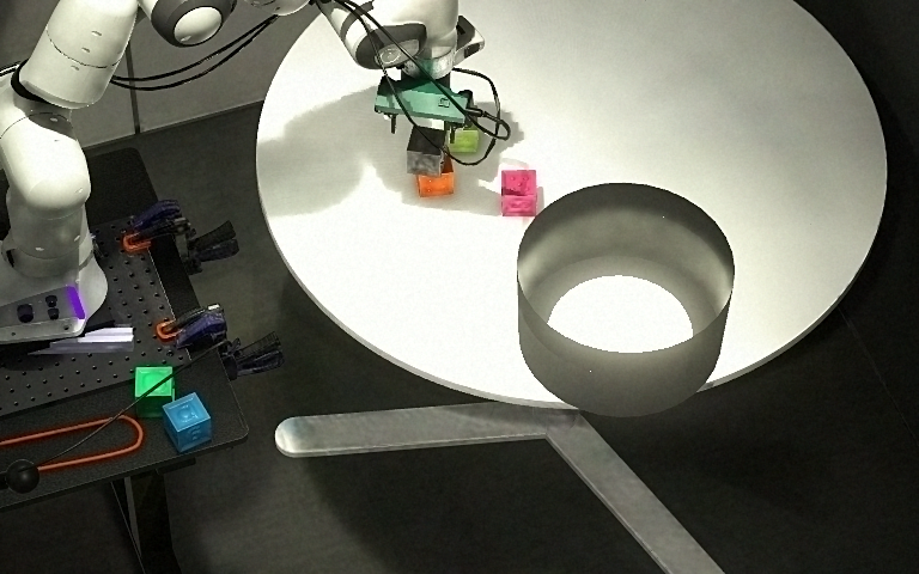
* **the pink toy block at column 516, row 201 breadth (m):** 0.06
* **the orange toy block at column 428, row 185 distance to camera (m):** 4.54
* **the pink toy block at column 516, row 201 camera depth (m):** 4.51
